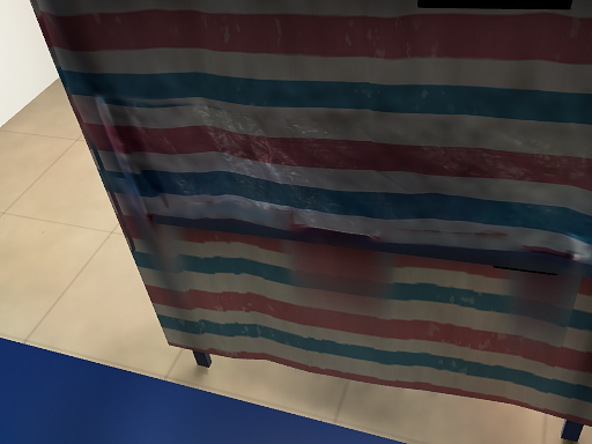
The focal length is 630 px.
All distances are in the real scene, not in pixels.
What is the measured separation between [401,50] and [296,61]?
205 millimetres

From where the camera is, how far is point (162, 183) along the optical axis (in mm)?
1558

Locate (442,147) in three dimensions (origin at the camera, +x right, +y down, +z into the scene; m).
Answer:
(0.296, -0.151, 1.267)

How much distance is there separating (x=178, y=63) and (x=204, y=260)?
599mm

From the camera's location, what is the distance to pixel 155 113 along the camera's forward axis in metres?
1.398

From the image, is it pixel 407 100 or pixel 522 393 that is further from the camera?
pixel 522 393

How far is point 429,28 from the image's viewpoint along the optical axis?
1111mm

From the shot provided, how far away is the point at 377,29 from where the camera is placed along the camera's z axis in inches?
44.18

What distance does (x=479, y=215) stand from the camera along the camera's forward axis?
136.0 centimetres

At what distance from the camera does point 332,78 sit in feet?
3.992

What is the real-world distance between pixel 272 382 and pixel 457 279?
0.827 m

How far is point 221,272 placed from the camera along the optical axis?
1.735m

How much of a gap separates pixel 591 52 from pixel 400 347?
37.37 inches

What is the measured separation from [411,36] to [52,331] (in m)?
1.807

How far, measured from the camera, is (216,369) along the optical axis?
2.125 m

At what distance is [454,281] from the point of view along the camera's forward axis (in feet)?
4.947

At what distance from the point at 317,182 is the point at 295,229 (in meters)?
0.182

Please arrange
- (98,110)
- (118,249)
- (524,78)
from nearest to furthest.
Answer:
(524,78), (98,110), (118,249)

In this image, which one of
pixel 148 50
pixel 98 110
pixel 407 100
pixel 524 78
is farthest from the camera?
pixel 98 110

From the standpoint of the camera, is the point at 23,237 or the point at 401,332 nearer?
the point at 401,332

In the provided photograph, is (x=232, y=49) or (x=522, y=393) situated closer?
(x=232, y=49)

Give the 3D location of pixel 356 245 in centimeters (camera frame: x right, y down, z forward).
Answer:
(14.3, 5.6, 147.3)

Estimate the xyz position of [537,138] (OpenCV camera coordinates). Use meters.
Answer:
(0.459, -0.160, 1.191)
